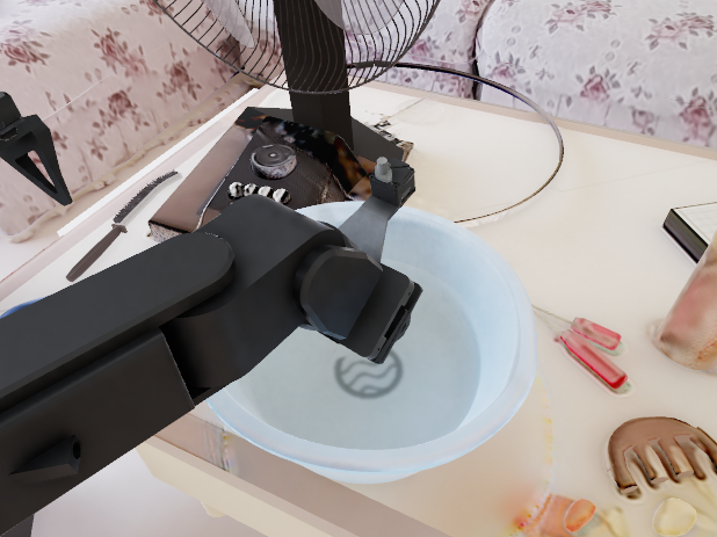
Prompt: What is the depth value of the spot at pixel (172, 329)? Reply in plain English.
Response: About 252 millimetres.

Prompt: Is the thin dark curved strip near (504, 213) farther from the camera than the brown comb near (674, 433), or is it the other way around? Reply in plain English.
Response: The thin dark curved strip sits farther back.

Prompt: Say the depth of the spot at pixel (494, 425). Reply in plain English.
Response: 342 millimetres from the camera.

